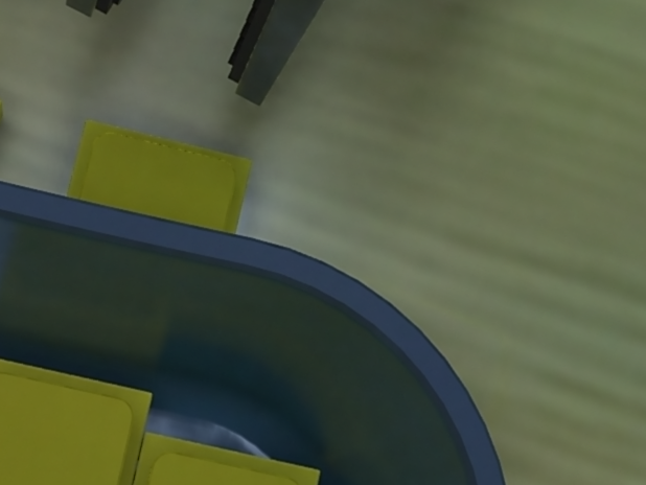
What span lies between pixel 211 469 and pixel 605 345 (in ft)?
0.27

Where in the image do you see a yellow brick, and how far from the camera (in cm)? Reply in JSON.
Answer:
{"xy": [17, 454], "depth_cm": 30.8}

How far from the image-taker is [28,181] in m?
0.34

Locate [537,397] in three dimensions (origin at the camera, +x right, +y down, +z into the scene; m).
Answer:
(0.040, 0.029, 0.341)

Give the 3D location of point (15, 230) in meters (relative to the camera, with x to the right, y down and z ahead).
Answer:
(-0.048, -0.002, 0.280)

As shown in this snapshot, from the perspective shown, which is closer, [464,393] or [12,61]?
[464,393]

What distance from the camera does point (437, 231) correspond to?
344 millimetres

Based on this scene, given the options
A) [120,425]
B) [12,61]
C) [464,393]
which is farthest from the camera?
[12,61]

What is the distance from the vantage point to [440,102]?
34.9cm

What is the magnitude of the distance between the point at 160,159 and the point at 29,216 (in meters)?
0.05

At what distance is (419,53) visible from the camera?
1.151 ft

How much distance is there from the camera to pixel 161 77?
0.34m

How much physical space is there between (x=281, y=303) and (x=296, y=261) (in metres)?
0.01

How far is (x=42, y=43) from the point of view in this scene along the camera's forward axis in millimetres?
340

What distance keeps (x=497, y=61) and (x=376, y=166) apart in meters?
0.03

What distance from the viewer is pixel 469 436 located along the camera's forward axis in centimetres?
27.7

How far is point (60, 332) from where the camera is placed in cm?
31.5
